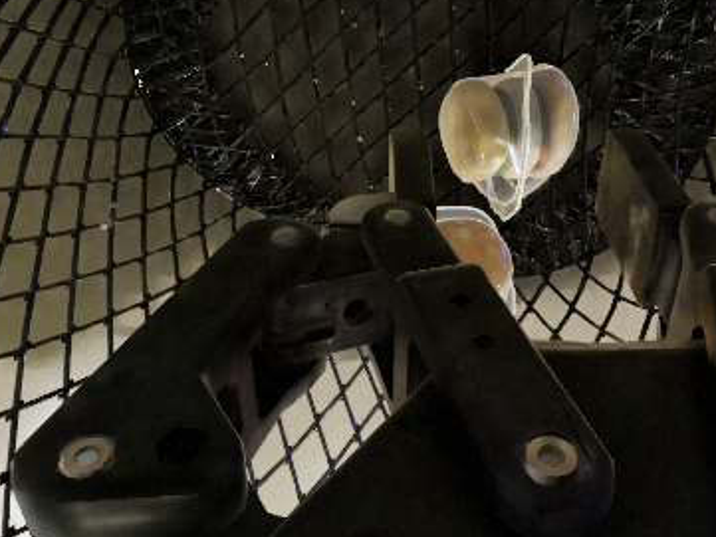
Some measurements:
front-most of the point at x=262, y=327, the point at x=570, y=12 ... point at x=262, y=327
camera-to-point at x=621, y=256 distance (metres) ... 0.151
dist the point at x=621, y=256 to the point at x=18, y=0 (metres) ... 0.148
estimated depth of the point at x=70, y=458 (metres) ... 0.081
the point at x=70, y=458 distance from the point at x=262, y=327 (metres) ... 0.051
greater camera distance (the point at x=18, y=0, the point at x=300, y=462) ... point at x=300, y=462
